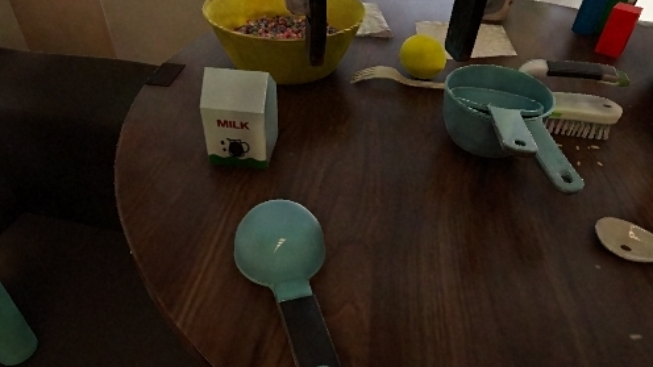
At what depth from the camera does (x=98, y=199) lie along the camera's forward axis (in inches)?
47.96

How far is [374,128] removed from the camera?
1.443ft

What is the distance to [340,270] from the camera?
1.005 feet

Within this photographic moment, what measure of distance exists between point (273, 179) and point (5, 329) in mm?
864

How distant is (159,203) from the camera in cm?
34.9

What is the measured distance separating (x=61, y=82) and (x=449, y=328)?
119.1 cm

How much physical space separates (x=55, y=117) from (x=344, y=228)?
100.3cm

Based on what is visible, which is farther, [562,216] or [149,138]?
[149,138]

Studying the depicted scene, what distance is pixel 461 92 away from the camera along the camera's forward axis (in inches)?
16.85

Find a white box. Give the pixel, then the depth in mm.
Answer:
(253, 108), 351 mm

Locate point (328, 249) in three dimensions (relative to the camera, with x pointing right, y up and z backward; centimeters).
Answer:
(0.1, -4.6, -32.0)

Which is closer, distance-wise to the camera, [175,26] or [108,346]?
[108,346]

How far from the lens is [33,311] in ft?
3.570

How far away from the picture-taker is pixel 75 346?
3.361ft

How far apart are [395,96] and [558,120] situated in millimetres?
162

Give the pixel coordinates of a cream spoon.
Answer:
(623,232)

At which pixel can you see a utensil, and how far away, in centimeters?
(385, 71), 49.9 centimeters

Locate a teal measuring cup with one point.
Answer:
(461, 122)

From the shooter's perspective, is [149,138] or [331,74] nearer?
[149,138]

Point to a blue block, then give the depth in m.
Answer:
(589,19), 0.625 m

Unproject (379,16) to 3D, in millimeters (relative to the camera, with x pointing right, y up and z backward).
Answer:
(77, 240, -657)

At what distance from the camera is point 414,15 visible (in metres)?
0.676

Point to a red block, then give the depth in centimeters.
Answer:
[628,19], 55.6 centimeters
